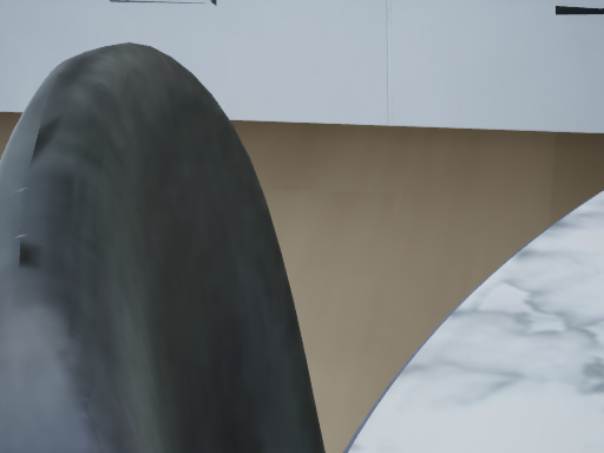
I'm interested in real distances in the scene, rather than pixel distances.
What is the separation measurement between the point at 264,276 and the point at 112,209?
0.179 meters

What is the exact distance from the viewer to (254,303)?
2.312 feet

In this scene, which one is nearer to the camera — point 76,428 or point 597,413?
point 76,428

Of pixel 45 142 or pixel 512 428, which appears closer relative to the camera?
pixel 512 428

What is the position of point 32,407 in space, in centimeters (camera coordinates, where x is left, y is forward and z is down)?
(5.4, 43.6, 3.6)

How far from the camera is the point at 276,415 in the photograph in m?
0.716

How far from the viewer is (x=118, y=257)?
0.534 metres

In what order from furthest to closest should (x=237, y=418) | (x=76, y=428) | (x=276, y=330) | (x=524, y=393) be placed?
(x=276, y=330)
(x=237, y=418)
(x=524, y=393)
(x=76, y=428)

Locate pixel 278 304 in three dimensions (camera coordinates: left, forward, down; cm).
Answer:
(0.8, 74.0, 2.7)

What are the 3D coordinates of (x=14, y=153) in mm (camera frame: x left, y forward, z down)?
(74, 560, -19)

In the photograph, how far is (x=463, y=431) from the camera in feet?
1.705

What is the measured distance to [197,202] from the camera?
65.5cm

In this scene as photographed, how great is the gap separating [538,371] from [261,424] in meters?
0.164

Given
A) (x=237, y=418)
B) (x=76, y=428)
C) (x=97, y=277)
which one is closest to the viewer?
(x=76, y=428)

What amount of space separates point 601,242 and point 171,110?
133mm

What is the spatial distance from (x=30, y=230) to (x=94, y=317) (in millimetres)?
42

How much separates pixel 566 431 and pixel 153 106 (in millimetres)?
176

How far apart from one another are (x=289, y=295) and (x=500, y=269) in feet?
0.549

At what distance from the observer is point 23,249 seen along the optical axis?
0.495m

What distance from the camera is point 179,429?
567 millimetres

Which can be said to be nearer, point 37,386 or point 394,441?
point 37,386

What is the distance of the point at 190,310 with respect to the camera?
0.623m

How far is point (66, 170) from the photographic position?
54.4cm
